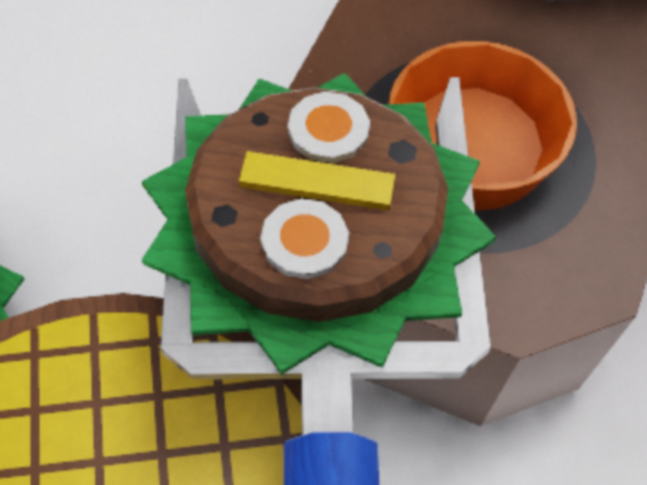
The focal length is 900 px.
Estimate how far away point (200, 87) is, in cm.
47.1
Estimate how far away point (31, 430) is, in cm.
29.1
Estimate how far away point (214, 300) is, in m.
0.261
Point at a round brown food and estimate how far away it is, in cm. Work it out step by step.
Position in the image: (333, 248)
Opposite edges: (158, 234), (476, 214)
Size in the image = sqrt((476 - 158)^2 + (234 - 214)^2) = 319 px
True size: about 9.6 cm
Depth = focal length * true size / size in the image = 900 * 9.6 / 319 = 27.1 cm
